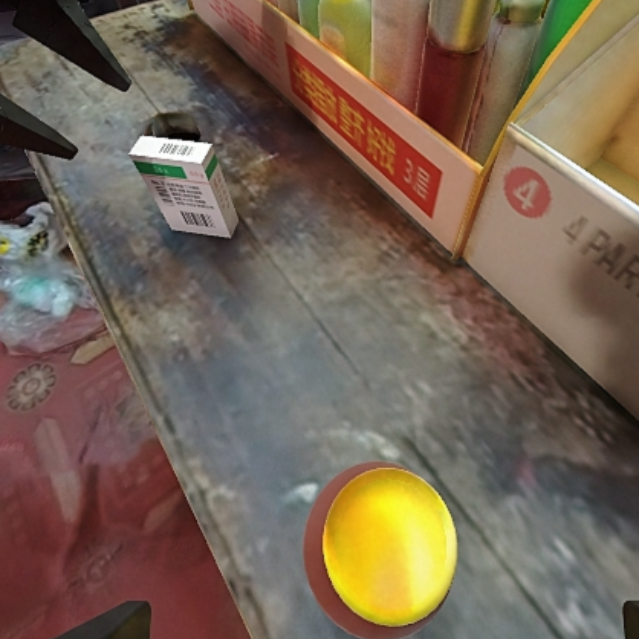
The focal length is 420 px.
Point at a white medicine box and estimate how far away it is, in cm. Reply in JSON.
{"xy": [190, 175], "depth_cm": 28.7}
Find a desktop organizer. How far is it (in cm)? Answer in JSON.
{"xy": [360, 120], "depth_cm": 34.2}
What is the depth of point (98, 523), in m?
0.92
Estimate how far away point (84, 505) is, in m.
0.94
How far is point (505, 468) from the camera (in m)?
0.25
